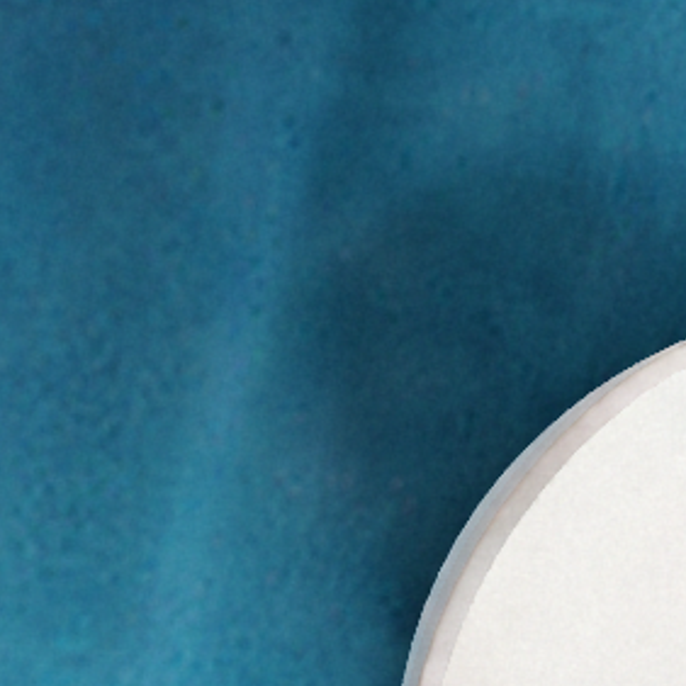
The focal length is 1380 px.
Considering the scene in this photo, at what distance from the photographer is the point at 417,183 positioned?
203 mm

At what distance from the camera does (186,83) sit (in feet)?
0.63

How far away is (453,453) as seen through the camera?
20.7 cm

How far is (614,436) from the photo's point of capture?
0.627ft

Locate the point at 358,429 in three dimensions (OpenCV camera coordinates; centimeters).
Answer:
(0.2, 1.3, 20.3)

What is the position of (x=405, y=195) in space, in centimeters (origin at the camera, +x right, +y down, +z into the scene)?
(0.9, -2.1, 20.3)

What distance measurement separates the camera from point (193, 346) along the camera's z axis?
195 millimetres

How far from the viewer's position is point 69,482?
19.2cm

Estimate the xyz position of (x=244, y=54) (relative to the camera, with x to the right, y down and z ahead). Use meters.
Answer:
(-0.013, -0.040, 0.195)

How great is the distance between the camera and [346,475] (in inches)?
7.97

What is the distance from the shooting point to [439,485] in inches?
8.13

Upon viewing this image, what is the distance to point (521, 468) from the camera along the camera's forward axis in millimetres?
157
